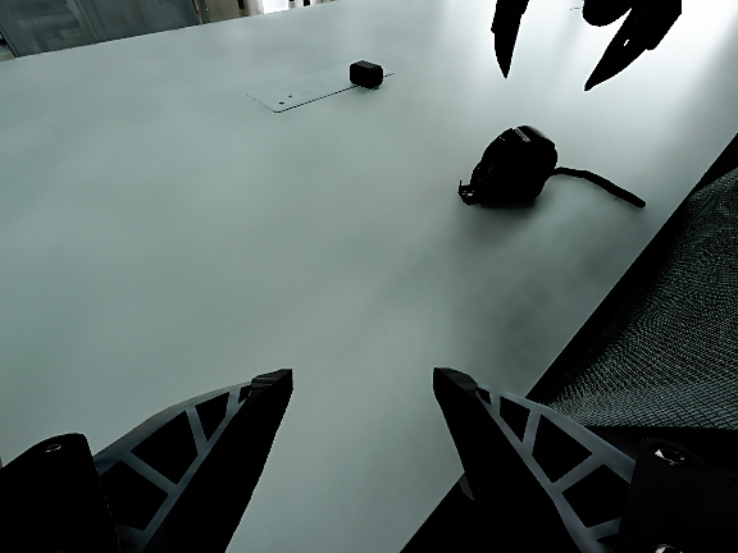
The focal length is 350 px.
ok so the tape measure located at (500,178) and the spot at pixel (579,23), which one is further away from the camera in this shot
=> Probably the spot at pixel (579,23).
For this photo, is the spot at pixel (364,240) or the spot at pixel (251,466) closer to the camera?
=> It's the spot at pixel (251,466).
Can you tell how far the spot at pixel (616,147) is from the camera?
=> About 553 millimeters.
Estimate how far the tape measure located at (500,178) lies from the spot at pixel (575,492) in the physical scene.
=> About 412 millimeters.
